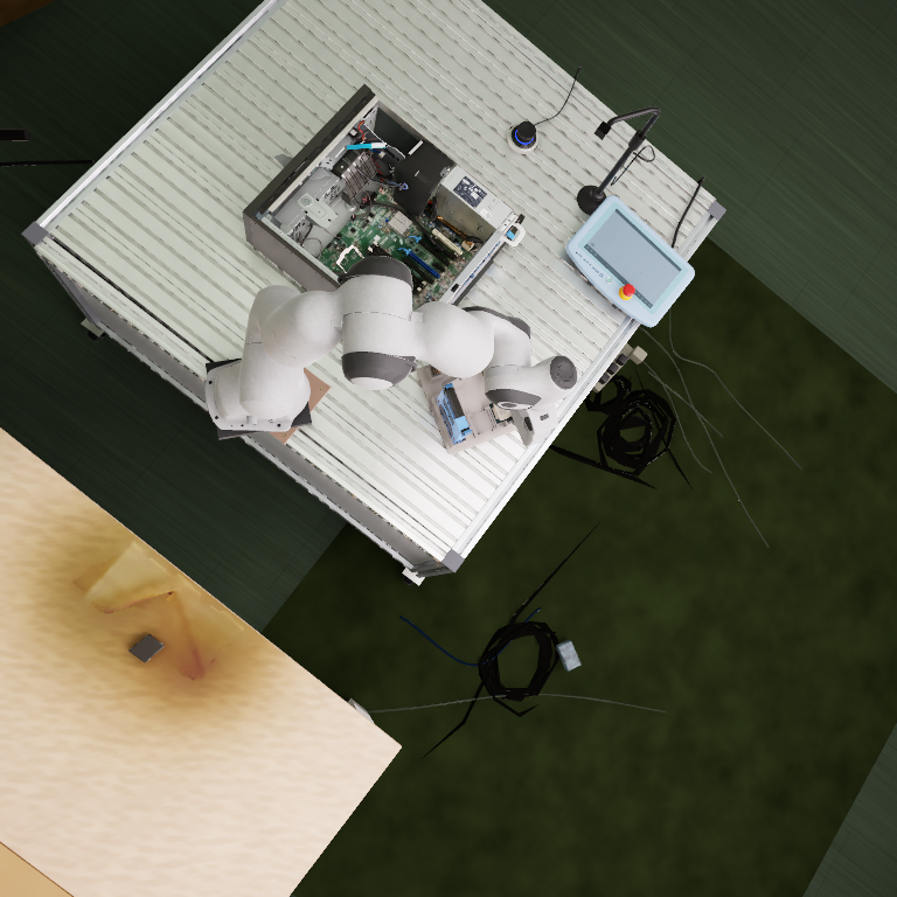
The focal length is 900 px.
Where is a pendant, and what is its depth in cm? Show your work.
Location: (648, 261)
Opposite edges: (606, 197), (694, 272)
Apparent span = sqrt((694 - 606)^2 + (272 - 197)^2) = 116 px
Actual span: about 29.3 cm
Distance = focal length * actual span / apparent span = 900 * 29.3 / 116 = 227.3 cm
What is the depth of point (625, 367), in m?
3.08
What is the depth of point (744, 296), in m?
3.23
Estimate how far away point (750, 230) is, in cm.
327.7
